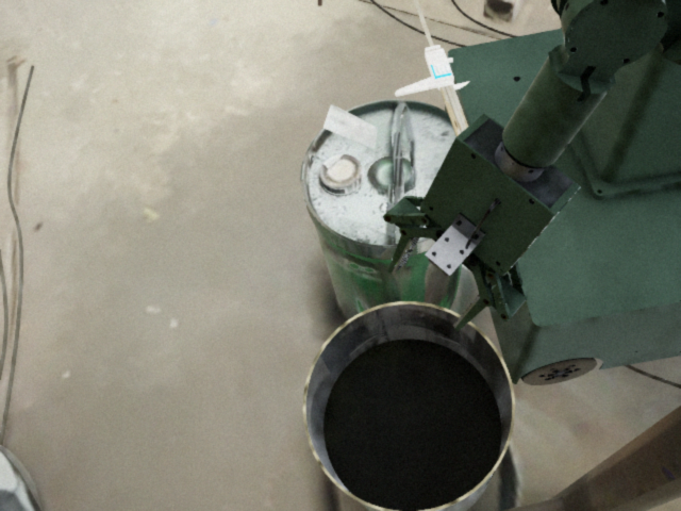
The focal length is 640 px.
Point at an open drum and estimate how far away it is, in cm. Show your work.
Location: (396, 435)
Edge pixels: (303, 406), (514, 406)
Size in pixels = 514 - 303 = 211 px
Physical size ≈ 31.0 cm
Depth = focal length * physical size / size in pixels = 640 * 31.0 / 211 = 94.0 cm
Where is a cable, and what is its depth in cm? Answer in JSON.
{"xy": [17, 221], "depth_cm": 146.3}
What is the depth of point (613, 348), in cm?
101.4
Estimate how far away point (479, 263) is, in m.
0.554
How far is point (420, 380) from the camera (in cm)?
107.4
